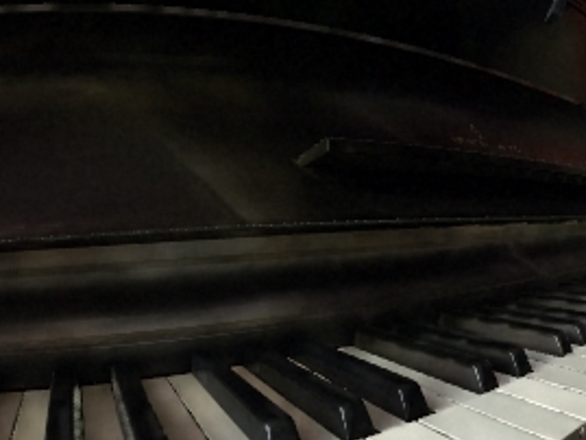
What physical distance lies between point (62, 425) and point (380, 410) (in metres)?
0.116

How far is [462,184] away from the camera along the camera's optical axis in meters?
0.333

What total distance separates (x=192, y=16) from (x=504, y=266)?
0.985ft

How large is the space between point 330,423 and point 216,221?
0.115 meters

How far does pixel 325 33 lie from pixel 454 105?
0.167m

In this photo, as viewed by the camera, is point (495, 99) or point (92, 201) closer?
point (92, 201)

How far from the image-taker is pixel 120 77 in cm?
28.5

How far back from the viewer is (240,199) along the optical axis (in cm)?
23.8

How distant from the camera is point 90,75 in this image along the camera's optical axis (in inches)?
10.83

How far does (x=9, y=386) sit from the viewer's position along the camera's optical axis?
16.9cm

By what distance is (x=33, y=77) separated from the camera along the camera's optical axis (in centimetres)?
25.7

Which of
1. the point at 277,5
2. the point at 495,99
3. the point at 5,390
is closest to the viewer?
the point at 5,390

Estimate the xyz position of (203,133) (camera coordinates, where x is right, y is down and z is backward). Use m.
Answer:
(-0.055, -0.054, -0.274)

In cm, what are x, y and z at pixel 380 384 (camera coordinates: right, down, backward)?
(3.5, 6.3, -16.6)

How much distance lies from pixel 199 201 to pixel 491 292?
0.225m

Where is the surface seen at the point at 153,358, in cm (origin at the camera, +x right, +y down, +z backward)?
(-6.7, 6.7, -20.2)

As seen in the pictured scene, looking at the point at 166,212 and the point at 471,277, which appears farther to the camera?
the point at 471,277

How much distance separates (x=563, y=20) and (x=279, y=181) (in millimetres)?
735

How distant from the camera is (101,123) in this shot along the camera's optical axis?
253mm

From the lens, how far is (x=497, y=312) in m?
0.273

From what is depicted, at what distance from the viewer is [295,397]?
172 mm

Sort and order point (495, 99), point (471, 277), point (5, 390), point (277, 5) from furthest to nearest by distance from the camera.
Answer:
point (495, 99) > point (277, 5) > point (471, 277) > point (5, 390)
